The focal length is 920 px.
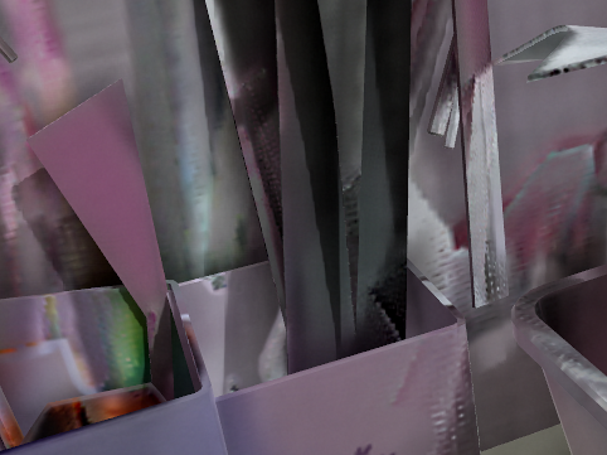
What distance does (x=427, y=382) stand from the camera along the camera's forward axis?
222mm

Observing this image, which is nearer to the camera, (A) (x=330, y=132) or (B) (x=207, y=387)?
(B) (x=207, y=387)

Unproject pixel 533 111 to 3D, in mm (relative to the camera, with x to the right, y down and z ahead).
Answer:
(72, -36, 288)

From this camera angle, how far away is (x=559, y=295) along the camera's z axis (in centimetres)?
27.6

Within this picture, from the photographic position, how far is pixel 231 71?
254 mm

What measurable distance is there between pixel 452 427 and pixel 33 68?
145mm

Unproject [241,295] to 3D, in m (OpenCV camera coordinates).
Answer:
(-0.018, 0.020, 0.271)

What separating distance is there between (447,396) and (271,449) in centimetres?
4.5

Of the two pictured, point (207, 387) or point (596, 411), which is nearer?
point (207, 387)

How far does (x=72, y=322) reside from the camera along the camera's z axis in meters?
0.261

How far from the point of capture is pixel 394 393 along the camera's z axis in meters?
0.221

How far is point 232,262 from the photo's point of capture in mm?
280

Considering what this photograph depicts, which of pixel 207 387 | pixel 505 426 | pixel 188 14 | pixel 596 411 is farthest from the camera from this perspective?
pixel 505 426

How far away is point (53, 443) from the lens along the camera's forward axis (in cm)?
19.5

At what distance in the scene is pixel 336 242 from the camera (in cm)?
24.6

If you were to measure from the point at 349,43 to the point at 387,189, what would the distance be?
0.140ft

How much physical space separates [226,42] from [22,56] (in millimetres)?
55
